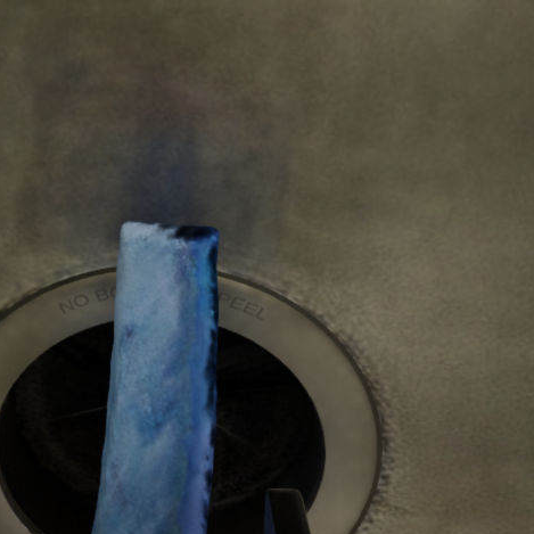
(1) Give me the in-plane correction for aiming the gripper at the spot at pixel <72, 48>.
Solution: 1.1 cm to the left, 9.3 cm up.
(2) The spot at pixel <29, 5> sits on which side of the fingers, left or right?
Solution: Left.
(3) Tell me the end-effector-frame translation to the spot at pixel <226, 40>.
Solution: 2.1 cm to the right, 9.4 cm up, 2.9 cm forward.
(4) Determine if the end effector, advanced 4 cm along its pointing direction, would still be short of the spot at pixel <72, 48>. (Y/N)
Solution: N.
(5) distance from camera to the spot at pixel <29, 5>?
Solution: About 17.6 cm.
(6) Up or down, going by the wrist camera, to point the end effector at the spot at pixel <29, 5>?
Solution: Up.
